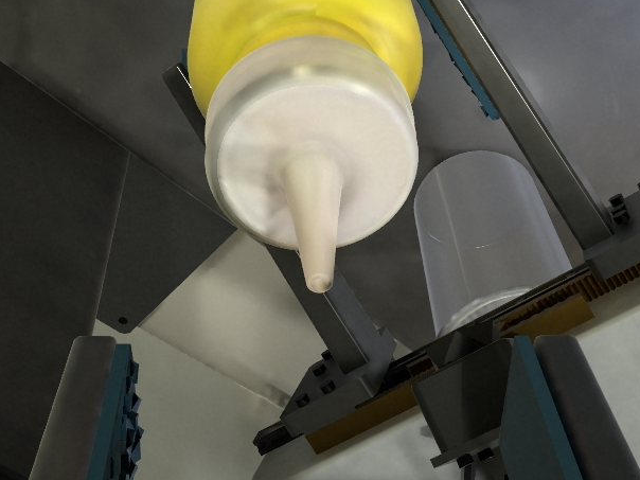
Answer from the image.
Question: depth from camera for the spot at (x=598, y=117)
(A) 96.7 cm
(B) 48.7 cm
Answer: (B)

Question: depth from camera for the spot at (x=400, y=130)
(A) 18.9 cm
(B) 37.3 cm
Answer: (A)

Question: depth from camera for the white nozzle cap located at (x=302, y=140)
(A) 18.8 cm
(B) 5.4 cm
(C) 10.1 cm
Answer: (A)

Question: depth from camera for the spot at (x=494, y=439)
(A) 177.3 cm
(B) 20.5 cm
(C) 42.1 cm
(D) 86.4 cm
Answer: (B)

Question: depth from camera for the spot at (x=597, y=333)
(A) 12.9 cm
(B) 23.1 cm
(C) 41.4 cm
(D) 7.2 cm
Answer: (B)

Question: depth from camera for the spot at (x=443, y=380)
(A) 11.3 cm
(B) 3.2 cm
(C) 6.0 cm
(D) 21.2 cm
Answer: (D)

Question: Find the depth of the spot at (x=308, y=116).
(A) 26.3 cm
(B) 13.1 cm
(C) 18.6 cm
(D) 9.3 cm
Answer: (C)

